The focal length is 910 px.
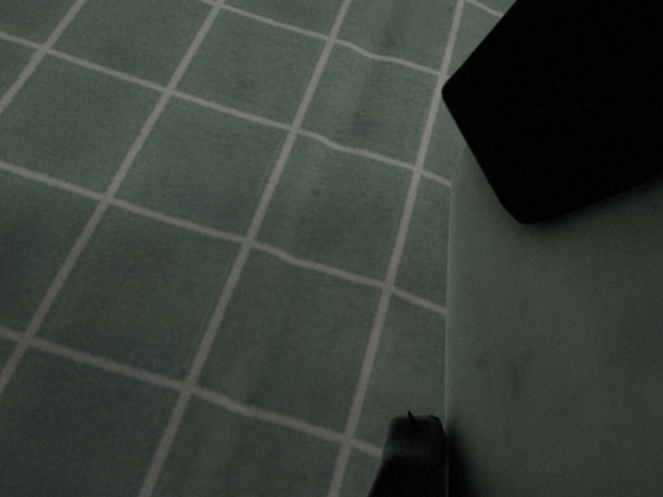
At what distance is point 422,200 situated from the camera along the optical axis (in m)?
0.27

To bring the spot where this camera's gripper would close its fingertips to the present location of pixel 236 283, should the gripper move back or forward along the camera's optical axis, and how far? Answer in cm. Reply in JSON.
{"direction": "forward", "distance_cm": 11.4}

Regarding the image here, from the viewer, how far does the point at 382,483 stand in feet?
0.31

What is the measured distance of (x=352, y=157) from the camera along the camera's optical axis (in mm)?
271

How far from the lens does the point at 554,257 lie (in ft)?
0.33

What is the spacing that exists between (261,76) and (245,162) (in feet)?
0.13

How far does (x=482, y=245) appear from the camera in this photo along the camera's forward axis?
0.11m

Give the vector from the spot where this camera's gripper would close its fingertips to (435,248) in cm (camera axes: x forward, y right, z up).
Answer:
(13.8, -2.0, 2.9)

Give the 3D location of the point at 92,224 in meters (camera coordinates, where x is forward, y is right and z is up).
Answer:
(0.236, -0.062, 0.006)

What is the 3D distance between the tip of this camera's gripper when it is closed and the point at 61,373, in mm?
143

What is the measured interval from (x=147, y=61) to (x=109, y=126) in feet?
0.10

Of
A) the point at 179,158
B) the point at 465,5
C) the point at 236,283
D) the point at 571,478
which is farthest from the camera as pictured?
the point at 465,5

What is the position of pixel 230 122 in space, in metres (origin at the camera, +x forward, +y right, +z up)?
(0.270, -0.030, 0.037)

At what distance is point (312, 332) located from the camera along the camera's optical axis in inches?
8.99

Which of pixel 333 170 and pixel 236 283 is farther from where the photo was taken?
pixel 333 170

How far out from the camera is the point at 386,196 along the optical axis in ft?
0.86

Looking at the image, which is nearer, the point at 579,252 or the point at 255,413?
the point at 579,252

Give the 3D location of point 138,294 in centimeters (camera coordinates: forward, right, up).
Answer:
(22.5, -4.8, -1.1)

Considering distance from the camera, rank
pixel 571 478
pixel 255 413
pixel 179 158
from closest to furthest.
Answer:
pixel 571 478 → pixel 255 413 → pixel 179 158

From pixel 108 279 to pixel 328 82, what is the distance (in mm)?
103

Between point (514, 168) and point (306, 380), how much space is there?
12.7 cm

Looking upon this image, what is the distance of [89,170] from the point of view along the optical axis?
0.25m

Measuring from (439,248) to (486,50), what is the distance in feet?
0.50

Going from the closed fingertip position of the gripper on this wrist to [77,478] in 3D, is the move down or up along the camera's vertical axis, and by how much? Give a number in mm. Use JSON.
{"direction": "down", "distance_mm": 20}

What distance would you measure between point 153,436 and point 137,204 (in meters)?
0.07

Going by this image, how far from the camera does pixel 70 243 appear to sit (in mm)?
231

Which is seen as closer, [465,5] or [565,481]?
[565,481]
